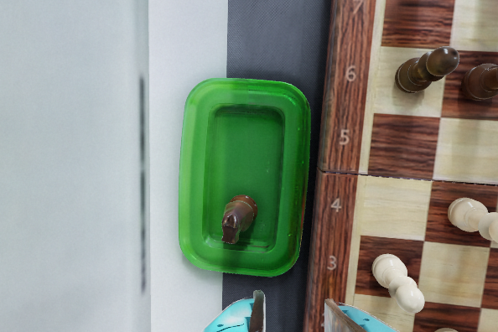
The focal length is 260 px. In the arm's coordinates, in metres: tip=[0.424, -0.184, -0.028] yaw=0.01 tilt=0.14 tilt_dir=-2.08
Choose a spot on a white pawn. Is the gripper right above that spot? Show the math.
White pawn: at (386, 267)
Spot straight below the gripper: (282, 242)
Error right in the picture ≈ 0.049 m
Error up in the picture ≈ 0.002 m
Picture right, in the arm's axes = (cos(yaw), sin(yaw)) = (cos(0.01), sin(0.01)) = (1.000, 0.010)
Picture up, in the arm's axes = (-sin(yaw), cos(yaw)) = (-0.010, 1.000)
Move = error right × picture right + error up × picture up = 0.049 × (1.000, 0.010) + 0.002 × (-0.010, 1.000) = (0.049, 0.002) m
Target = tip + move = (0.424, -0.184) + (0.049, 0.002) = (0.473, -0.182) m
Distance to move = √(0.049² + 0.002²) = 0.049 m
Lined up (within 0.02 m)? 0.049 ≥ 0.02, so no
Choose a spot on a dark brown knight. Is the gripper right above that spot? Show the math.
Dark brown knight: at (245, 209)
Spot straight below the gripper: (282, 242)
Error right in the picture ≈ -0.019 m
Error up in the picture ≈ 0.024 m
Picture right, in the arm's axes = (cos(yaw), sin(yaw)) = (cos(0.01), sin(0.01)) = (1.000, 0.010)
Picture up, in the arm's axes = (-sin(yaw), cos(yaw)) = (-0.010, 1.000)
Move = error right × picture right + error up × picture up = -0.019 × (1.000, 0.010) + 0.024 × (-0.010, 1.000) = (-0.019, 0.024) m
Target = tip + move = (0.424, -0.184) + (-0.019, 0.024) = (0.405, -0.160) m
Distance to move = √((-0.019)² + 0.024²) = 0.031 m
Lined up (within 0.02 m)? 0.031 ≥ 0.02, so no
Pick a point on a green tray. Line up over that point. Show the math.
Green tray: at (264, 154)
Spot straight below the gripper: (282, 242)
Error right in the picture ≈ -0.011 m
Error up in the picture ≈ 0.051 m
Picture right, in the arm's axes = (cos(yaw), sin(yaw)) = (cos(0.01), sin(0.01)) = (1.000, 0.010)
Picture up, in the arm's axes = (-sin(yaw), cos(yaw)) = (-0.010, 1.000)
Move = error right × picture right + error up × picture up = -0.011 × (1.000, 0.010) + 0.051 × (-0.010, 1.000) = (-0.012, 0.051) m
Target = tip + move = (0.424, -0.184) + (-0.012, 0.051) = (0.412, -0.133) m
Distance to move = √((-0.012)² + 0.051²) = 0.052 m
Already lined up (within 0.02 m)? 0.052 ≥ 0.02, so no
